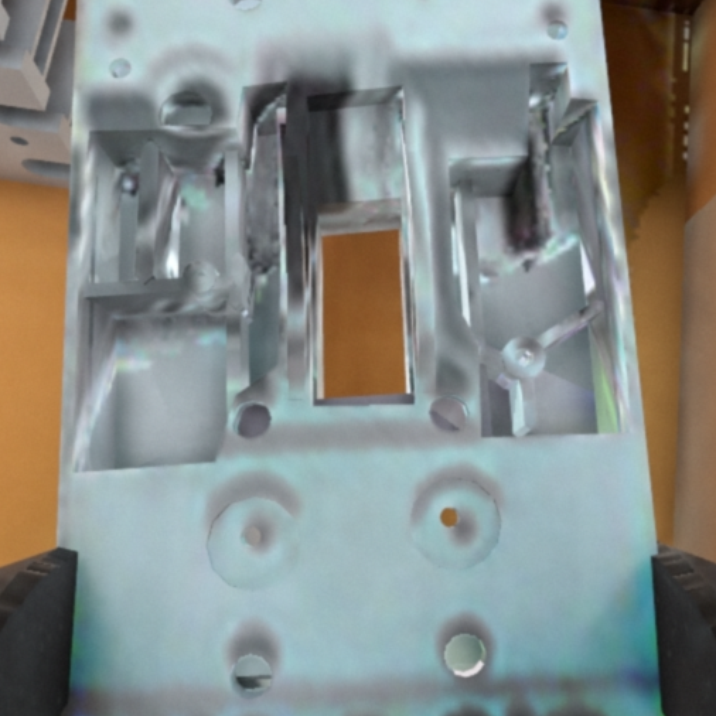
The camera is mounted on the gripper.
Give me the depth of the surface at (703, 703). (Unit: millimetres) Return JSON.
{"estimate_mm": 92}

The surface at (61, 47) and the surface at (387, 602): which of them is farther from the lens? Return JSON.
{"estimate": "surface at (61, 47)"}

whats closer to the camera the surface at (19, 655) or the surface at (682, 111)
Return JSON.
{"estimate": "surface at (19, 655)"}

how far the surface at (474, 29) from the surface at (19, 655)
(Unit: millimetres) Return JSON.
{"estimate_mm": 98}

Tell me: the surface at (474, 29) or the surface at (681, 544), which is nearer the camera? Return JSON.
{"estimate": "surface at (474, 29)"}

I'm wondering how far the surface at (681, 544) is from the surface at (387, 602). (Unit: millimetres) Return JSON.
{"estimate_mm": 122}

